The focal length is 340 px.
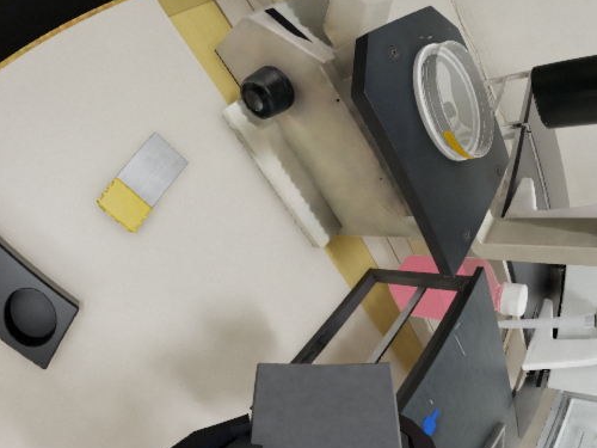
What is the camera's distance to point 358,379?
0.497 ft

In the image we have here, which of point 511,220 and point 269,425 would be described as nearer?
point 269,425

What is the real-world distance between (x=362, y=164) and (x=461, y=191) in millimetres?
91

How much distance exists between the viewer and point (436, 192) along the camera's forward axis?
8.74 inches

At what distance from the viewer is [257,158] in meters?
0.331

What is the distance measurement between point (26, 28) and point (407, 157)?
0.507 metres

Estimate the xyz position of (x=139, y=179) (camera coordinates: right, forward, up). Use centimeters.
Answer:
(-14.1, 27.3, 4.0)

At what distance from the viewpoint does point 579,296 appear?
1.390 ft

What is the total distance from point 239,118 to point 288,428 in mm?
270

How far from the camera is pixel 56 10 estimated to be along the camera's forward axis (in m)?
0.316

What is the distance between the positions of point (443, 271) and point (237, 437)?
18.9 cm

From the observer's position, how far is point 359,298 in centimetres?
41.5

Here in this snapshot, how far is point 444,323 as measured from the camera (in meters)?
0.288

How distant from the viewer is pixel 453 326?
277mm

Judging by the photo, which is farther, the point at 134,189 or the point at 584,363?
the point at 584,363

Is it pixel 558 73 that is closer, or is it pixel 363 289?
pixel 558 73

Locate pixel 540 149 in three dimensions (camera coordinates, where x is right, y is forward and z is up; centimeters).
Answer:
(44.1, 49.3, 14.1)
